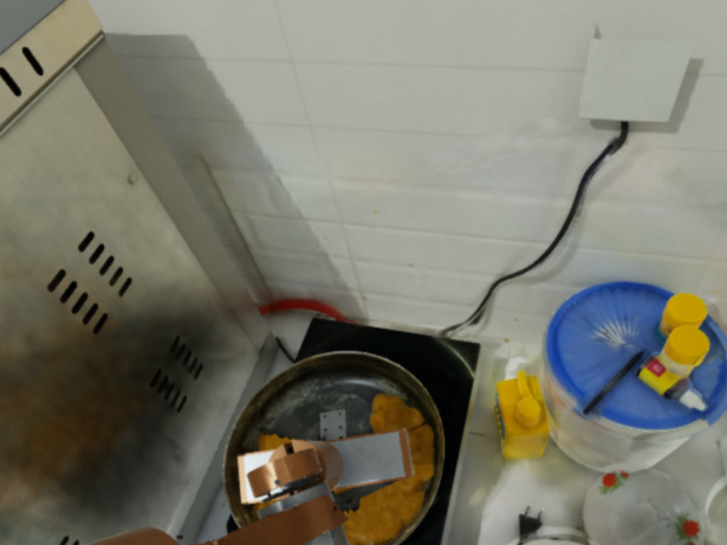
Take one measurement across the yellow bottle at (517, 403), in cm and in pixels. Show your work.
Real size: about 14.5 cm
Opposite edges: (509, 361), (529, 457)
Size in the image = sqrt((529 - 509)^2 + (457 - 361)^2) = 98 px
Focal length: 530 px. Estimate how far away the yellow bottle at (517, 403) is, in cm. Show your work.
Distance = focal length * real size / size in the image = 530 * 14.5 / 98 = 78.4 cm
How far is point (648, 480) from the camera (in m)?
0.748
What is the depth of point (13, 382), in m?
0.462
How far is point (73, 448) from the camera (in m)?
0.536
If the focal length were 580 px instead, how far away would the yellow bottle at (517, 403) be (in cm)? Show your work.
Distance = focal length * real size / size in the image = 580 * 14.5 / 98 = 85.8 cm
